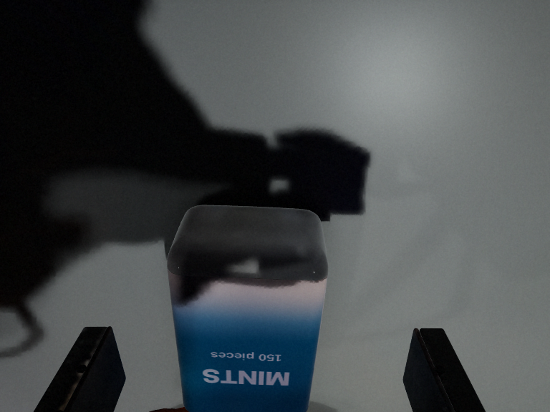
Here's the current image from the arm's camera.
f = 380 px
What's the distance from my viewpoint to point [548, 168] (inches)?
6.1 in
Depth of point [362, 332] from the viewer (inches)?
7.9 in
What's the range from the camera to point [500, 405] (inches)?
9.0 in
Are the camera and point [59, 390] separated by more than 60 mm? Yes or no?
yes
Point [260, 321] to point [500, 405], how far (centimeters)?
18.1 cm
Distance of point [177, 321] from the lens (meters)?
0.145 m
